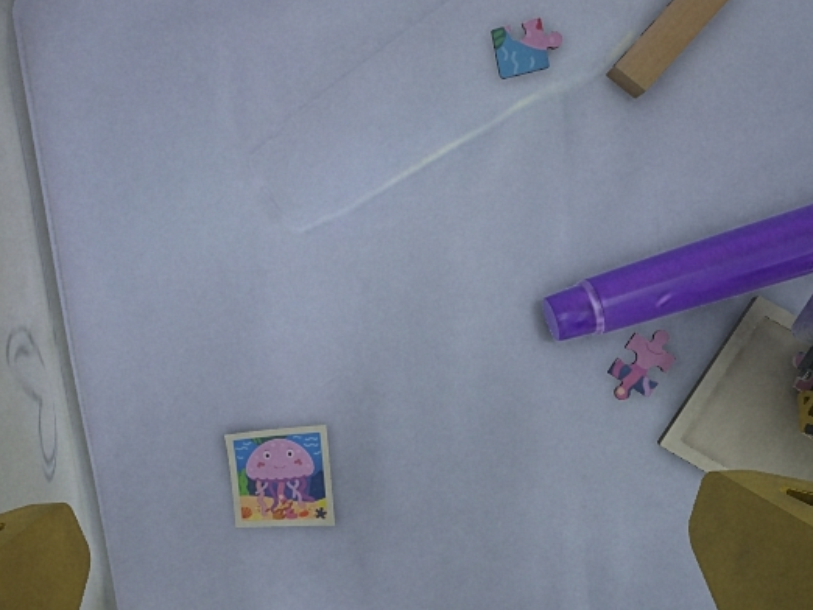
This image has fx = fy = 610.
[request] which closer to fingertip, the jellyfish picture puzzle at pixel [293, 470] or the light wooden block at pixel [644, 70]
Tell me briefly.
[reply] closer: the jellyfish picture puzzle
[request] does the gripper need to shift right to line up with the purple toy microphone
(yes/no)
[reply] yes
[request] Estimate the straight-line distance from the gripper tips to point [256, 315]. Answer in a sentence.
[reply] It measures 319 mm.
[request] Align with point [675, 363]: left or right? Tell me briefly.
[reply] My answer: right.
[request] sideways move needed to align with point [307, 574]? Tell me briefly.
[reply] Best guess: 27 mm to the left.
[request] how far do the fingers have to go forward to get to the purple toy microphone
Tell me briefly.
[reply] About 255 mm.
